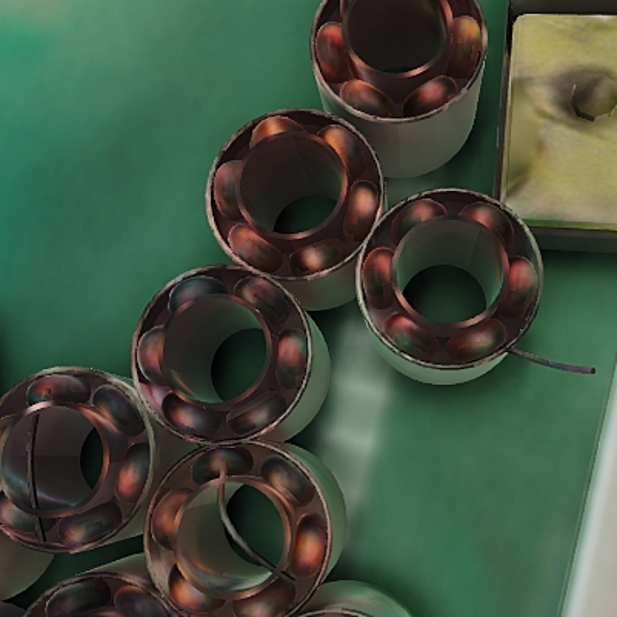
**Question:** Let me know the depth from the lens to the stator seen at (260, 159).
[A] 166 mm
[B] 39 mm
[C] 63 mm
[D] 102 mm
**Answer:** [A]

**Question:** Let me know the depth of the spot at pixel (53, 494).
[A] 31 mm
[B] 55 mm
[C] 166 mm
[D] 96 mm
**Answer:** [C]

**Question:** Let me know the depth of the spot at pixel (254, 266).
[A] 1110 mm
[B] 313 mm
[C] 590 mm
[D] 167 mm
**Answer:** [D]

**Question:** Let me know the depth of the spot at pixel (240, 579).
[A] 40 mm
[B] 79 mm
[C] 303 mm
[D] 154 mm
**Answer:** [D]

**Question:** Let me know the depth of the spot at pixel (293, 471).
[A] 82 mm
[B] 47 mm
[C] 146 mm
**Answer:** [C]

